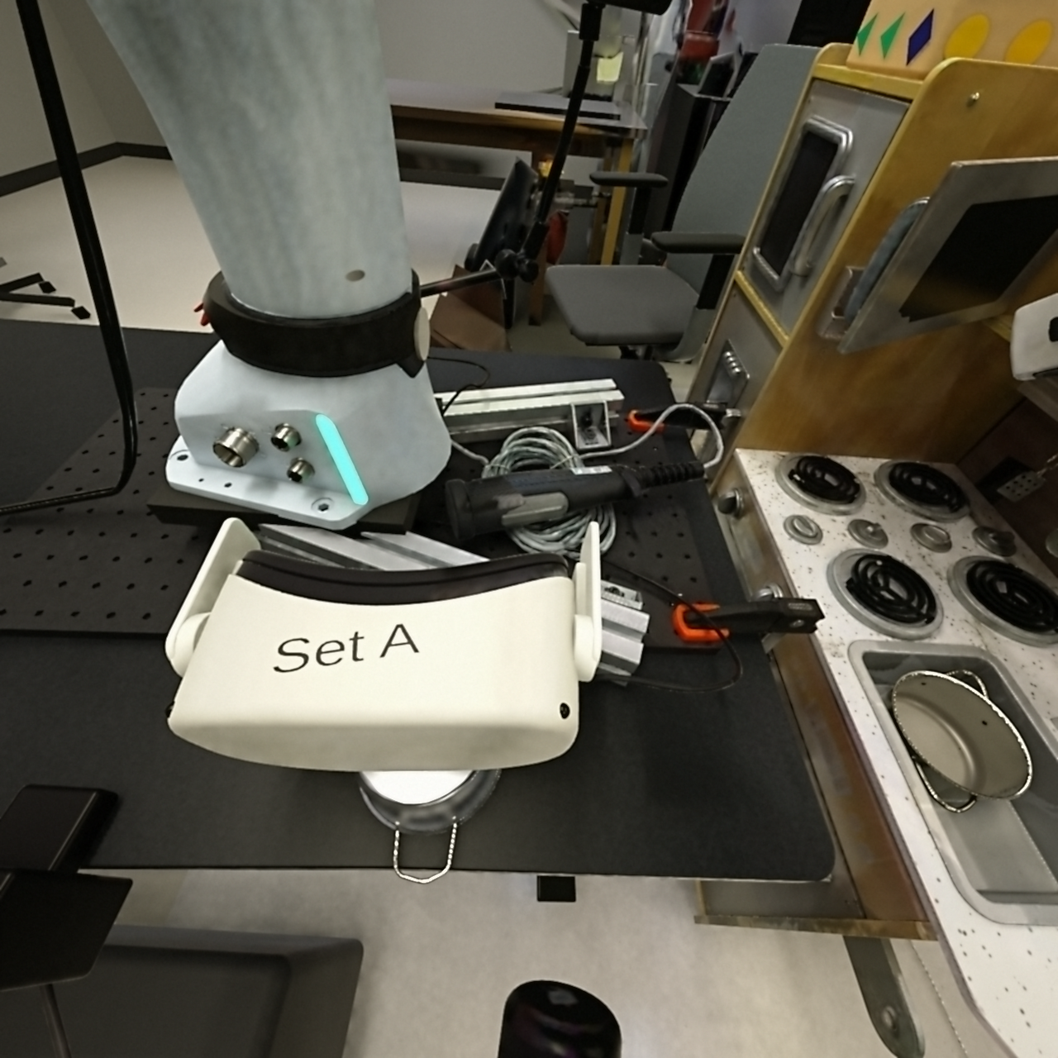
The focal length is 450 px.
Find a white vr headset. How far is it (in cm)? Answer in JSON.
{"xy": [518, 660], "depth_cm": 18.0}
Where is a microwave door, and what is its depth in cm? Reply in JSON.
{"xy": [994, 203], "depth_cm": 40.1}
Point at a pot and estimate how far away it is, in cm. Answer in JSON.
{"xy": [929, 721], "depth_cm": 54.2}
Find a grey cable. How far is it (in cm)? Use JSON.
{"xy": [552, 452], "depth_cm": 46.1}
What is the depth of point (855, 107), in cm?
52.3
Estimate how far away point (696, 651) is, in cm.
35.1
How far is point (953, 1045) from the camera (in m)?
0.71
